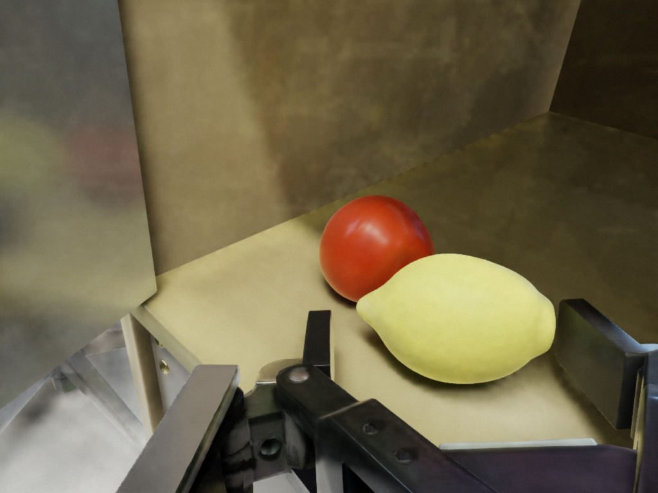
Distance (the spot at (173, 276), the yellow lemon at (470, 331)): 5 inches
the spot at (71, 484) behind the yellow lemon at (470, 331) (depth): 30 inches
camera-to-spot at (358, 291) distance: 7 inches
